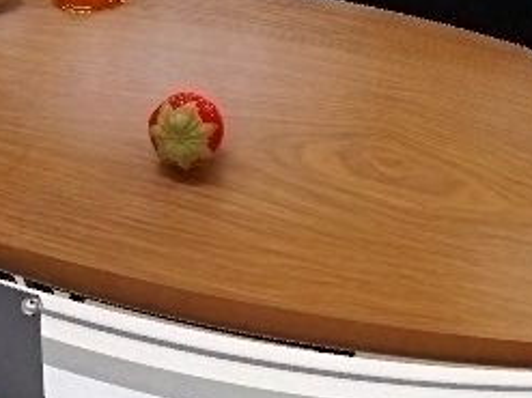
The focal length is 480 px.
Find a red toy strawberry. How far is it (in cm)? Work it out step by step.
Location: (179, 132)
Edge pixels: (170, 96), (203, 163)
Apparent size = √((203 − 170)² + (163 − 96)²) = 75 px
Physical size ≈ 3.8 cm
Depth = focal length × physical size ÷ apparent size = 480 × 3.8 ÷ 75 = 24.3 cm
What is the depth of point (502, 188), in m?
0.277
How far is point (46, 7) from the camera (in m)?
0.410
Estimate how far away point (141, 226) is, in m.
0.226
